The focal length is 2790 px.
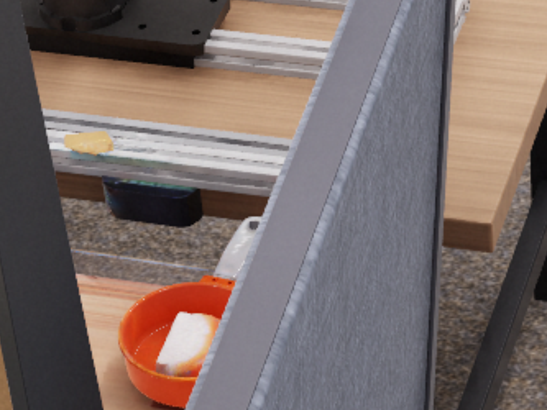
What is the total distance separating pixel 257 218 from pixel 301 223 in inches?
14.06

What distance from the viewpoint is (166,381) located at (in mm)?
1665

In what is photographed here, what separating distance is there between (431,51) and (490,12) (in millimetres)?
335

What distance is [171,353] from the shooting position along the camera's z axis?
1687 mm

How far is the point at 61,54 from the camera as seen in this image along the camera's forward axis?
1997 mm

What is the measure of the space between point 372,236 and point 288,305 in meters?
0.20

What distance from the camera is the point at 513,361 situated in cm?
248.4

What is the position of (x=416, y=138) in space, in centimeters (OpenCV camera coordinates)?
(8.5, -3.9, 166.6)

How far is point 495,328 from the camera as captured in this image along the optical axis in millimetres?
2308

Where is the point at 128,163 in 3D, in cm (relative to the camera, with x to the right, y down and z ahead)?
(-9.7, -2.8, 186.8)

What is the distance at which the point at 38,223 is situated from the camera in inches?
55.89

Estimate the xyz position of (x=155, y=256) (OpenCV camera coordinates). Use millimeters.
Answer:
(-112, 49, 2637)

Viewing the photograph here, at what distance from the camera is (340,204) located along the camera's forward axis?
1.45 m

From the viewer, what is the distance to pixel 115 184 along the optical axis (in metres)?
1.87

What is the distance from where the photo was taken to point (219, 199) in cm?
186.9
